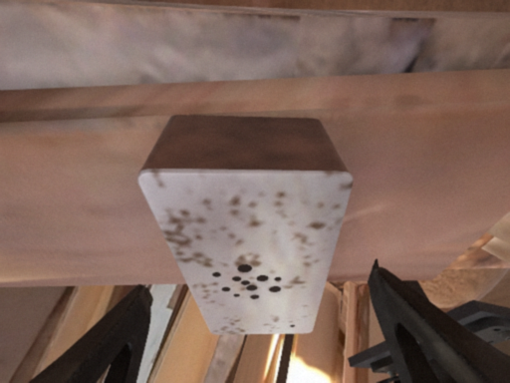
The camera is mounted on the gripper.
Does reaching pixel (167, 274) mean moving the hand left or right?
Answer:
left
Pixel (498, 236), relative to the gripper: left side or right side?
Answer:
right
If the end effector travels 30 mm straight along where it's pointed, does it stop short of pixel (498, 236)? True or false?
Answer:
true
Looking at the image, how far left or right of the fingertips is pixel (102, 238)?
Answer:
left 89 mm
